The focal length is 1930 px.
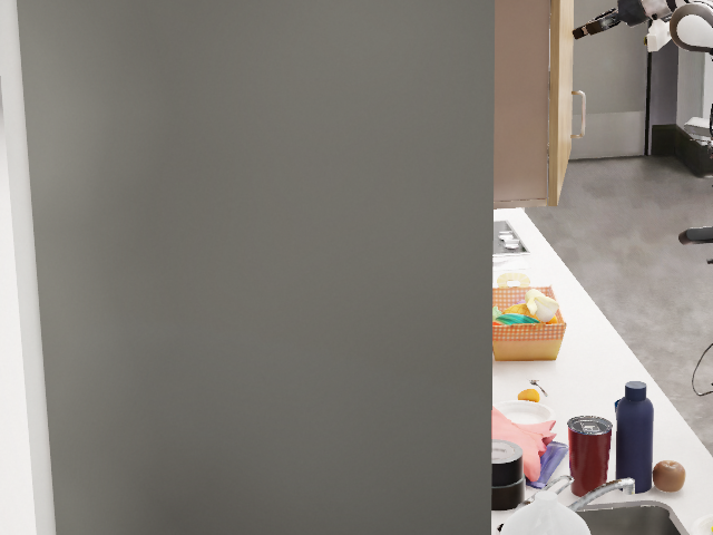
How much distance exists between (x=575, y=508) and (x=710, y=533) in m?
0.30

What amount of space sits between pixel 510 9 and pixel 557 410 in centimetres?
92.9

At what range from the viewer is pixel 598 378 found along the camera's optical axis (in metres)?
4.41

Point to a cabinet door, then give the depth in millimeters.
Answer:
(565,91), 4122 millimeters

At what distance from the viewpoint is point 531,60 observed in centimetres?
388.6

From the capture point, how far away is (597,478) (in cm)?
380.6

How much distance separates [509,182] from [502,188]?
0.064ft

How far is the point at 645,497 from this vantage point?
382.1cm

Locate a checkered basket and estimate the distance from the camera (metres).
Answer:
(507,338), 4.484 metres

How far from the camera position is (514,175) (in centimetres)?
396.0

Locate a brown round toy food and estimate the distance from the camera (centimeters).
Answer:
(671, 472), 381.1 centimeters

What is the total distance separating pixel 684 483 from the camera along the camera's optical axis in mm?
3881

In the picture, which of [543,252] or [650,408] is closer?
[650,408]

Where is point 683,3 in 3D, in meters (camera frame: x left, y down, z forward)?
(-0.703, -0.567, 4.146)

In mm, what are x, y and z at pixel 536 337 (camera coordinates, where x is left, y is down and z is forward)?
(-419, 162, 4485)

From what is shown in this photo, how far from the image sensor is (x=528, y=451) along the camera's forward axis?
154.27 inches

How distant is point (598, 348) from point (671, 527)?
2.835 feet

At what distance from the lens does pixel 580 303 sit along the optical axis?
4.89 meters

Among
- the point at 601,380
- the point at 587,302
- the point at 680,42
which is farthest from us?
the point at 587,302

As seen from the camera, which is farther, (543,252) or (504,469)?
(543,252)

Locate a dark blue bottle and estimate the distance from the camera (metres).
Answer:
(633, 431), 3.792 metres
